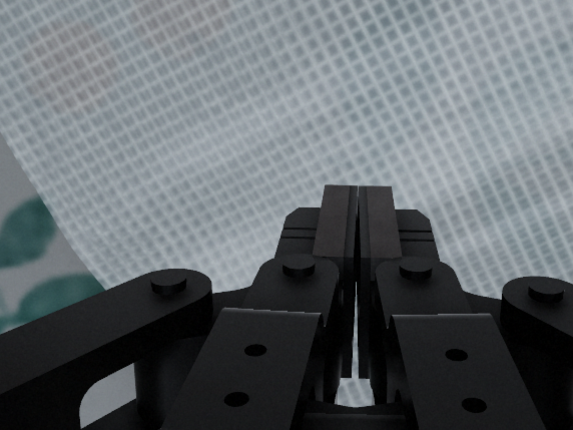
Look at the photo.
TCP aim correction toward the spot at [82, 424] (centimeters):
7.1 to the left and 6.4 down
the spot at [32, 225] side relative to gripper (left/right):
left
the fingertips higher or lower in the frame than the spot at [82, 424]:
higher
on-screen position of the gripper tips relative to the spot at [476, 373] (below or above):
above
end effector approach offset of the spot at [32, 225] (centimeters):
2.7
